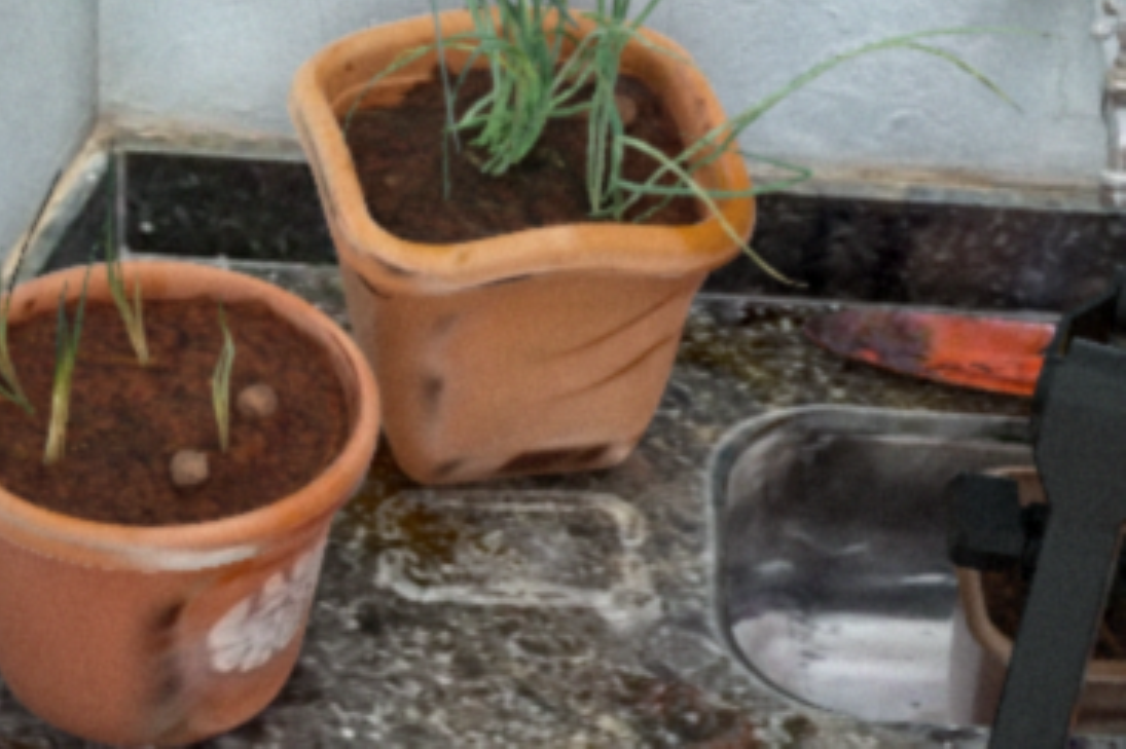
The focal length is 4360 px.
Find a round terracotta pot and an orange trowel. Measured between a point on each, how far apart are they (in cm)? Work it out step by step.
Round terracotta pot: at (72, 605), depth ≈ 245.2 cm
Orange trowel: at (997, 359), depth ≈ 286.5 cm
Gap across the image ≈ 59.8 cm
Depth gap = 286.5 - 245.2 = 41.3 cm
Distance = √(gap across the image² + depth gap²) = √(59.8² + 41.3²) = 72.7 cm
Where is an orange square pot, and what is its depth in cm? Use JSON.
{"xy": [553, 306], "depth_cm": 262.3}
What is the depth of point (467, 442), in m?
2.701
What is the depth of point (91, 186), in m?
2.836
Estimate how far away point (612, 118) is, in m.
2.638
